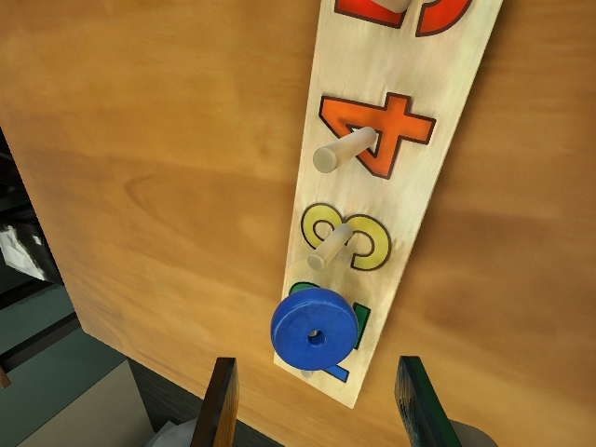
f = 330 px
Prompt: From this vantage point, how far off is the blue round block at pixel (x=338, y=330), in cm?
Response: 13.9 centimetres.

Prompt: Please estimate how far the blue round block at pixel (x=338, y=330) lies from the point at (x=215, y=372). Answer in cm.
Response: 5.2 centimetres.

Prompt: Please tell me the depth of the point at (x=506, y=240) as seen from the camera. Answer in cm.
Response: 12.0 centimetres.

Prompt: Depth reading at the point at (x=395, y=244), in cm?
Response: 13.0 centimetres.

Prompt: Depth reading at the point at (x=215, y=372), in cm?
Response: 11.5 centimetres.

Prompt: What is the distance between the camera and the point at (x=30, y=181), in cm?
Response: 29.5 centimetres.

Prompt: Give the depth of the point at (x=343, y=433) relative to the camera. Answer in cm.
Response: 21.4 centimetres.

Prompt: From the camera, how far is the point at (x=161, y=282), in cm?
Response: 25.2 centimetres.

